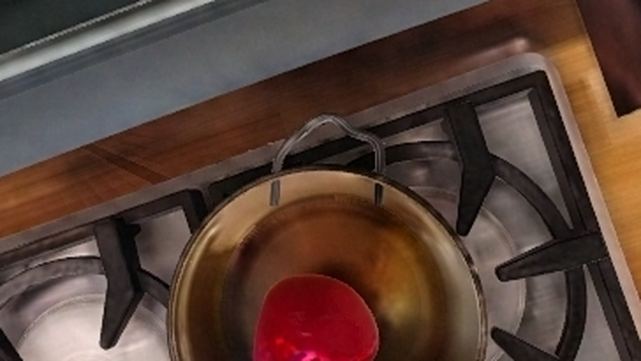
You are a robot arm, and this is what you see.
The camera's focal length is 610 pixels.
The picture puts pixel 448,194 at a depth of 0.23 meters.
Relative to the camera, pixel 346,97 sits at a depth of 0.25 meters.
The vector from pixel 448,194 to pixel 296,294 has a length of 0.08 meters.
Along the camera's viewing axis, pixel 409,7 is 0.17 meters out.
From the viewpoint of this photo, pixel 296,294 is 0.19 meters away.
The camera is separated from pixel 111,92 by 0.15 meters.
Of pixel 206,294 and pixel 58,282, the one with the larger depth is pixel 58,282.
